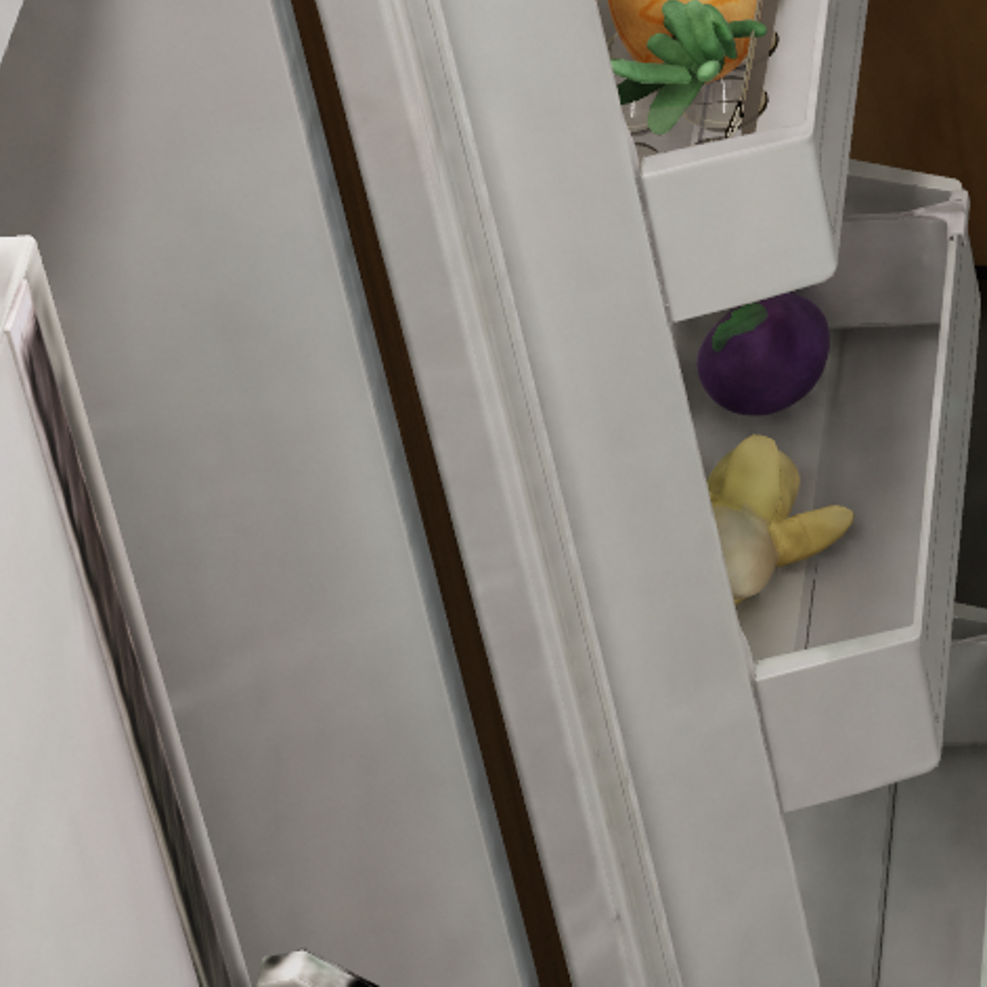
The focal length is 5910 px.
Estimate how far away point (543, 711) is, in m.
3.010
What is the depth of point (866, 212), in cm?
339.1
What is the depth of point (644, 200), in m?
2.878
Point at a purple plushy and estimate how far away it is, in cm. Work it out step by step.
Location: (763, 336)
Opposite edges: (697, 376), (829, 339)
Apparent size = √((829 - 697)² + (376 - 339)²) = 137 px
Actual size ≈ 7.7 cm
Distance = focal length · actual size / apparent size = 5910 · 7.7 / 137 = 332.2 cm
